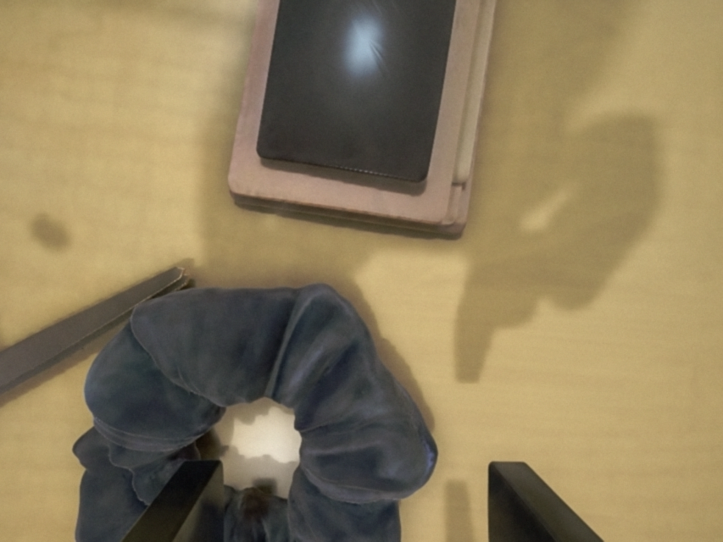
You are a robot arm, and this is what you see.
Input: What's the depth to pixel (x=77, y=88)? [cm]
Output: 10.3 cm.
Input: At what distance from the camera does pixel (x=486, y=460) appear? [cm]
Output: 10.9 cm.
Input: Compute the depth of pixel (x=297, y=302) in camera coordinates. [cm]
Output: 9.4 cm.
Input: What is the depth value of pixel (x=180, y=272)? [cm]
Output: 9.8 cm.
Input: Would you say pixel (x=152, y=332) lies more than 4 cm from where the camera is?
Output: Yes.
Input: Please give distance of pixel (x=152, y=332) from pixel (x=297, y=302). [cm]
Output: 3.7 cm.
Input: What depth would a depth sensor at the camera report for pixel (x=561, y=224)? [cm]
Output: 11.3 cm.
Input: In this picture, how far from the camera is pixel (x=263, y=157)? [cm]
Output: 9.7 cm.
